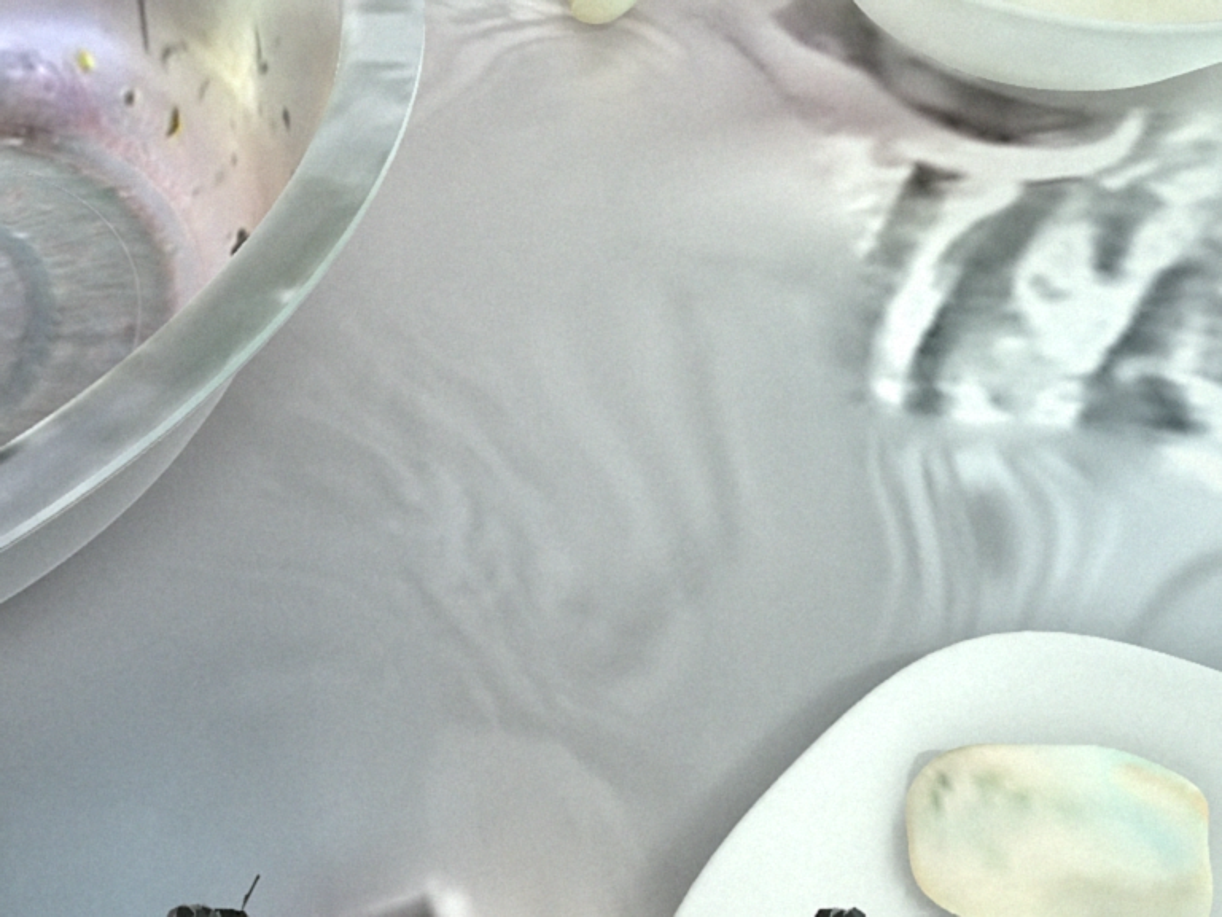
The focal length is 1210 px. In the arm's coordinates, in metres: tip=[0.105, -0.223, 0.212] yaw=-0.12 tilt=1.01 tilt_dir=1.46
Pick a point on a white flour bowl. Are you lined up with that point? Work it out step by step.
White flour bowl: at (1019, 39)
Where the gripper would land if it went straight down: below the image
Gap right in the image ≈ 0.111 m
Gap up in the image ≈ 0.254 m
Image right, in the arm's axes = (cos(yaw), sin(yaw)) = (cos(-0.12), sin(-0.12)) = (0.993, -0.120)
Image up, in the arm's axes = (-sin(yaw), cos(yaw)) = (0.120, 0.993)
Move = gap right · image right + gap up · image up = 0.111 · (0.993, -0.120) + 0.254 · (0.120, 0.993) = (0.141, 0.239) m
Target = tip + move = (0.105, -0.223) + (0.141, 0.239) = (0.246, 0.016) m
Distance to move = √(0.141² + 0.239²) = 0.277 m
Lined up (within 0.02 m)? 0.277 ≥ 0.02, so no
